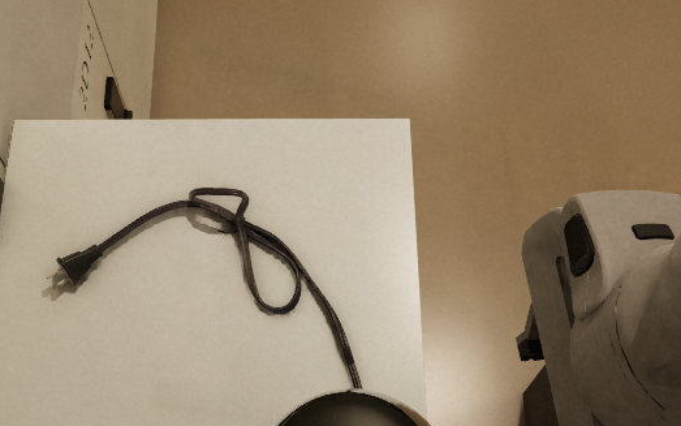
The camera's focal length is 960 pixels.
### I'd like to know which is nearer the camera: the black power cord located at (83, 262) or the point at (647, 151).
black power cord located at (83, 262)

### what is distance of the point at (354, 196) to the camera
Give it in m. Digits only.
0.93

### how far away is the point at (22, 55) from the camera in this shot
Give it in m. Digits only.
1.02

